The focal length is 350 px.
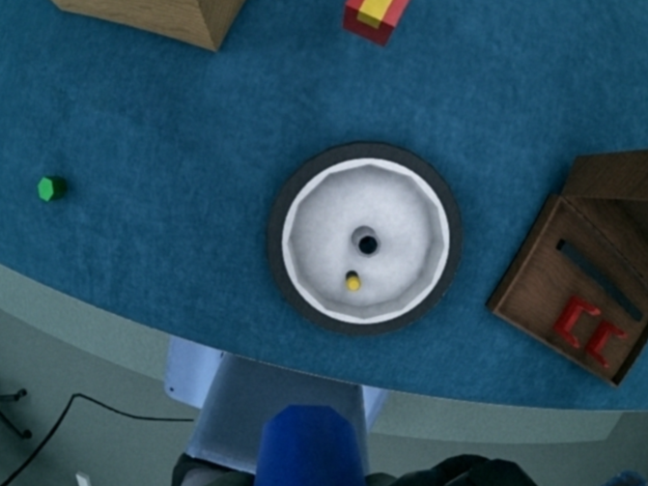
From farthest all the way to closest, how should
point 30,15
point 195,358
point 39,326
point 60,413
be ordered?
point 60,413 > point 39,326 > point 195,358 > point 30,15

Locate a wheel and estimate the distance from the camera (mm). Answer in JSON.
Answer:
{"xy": [329, 204], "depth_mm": 254}

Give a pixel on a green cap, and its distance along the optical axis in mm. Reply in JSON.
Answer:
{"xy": [52, 185], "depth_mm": 233}

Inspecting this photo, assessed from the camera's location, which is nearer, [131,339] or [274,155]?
[274,155]

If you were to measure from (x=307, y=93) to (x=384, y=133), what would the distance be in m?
0.06

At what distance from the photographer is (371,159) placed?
224 millimetres

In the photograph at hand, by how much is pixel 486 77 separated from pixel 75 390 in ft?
5.89

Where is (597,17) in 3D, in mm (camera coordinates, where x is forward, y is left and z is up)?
(218, -266, 220)

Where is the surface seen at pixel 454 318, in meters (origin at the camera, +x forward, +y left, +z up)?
(0.279, -0.111, -0.064)

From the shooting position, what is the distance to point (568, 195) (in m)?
0.23

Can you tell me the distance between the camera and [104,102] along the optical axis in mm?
239

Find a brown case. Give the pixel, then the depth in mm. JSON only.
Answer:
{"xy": [549, 270], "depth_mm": 266}

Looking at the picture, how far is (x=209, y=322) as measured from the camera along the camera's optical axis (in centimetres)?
27.9

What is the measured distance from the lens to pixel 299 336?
282 mm

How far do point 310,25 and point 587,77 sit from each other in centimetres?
25.1

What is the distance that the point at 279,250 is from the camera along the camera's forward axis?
23.7 cm

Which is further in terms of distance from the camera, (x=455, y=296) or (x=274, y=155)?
(x=455, y=296)

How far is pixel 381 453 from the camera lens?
4.184ft

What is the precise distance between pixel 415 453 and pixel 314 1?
1.56 m

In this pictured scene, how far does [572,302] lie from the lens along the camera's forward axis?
26.7 centimetres
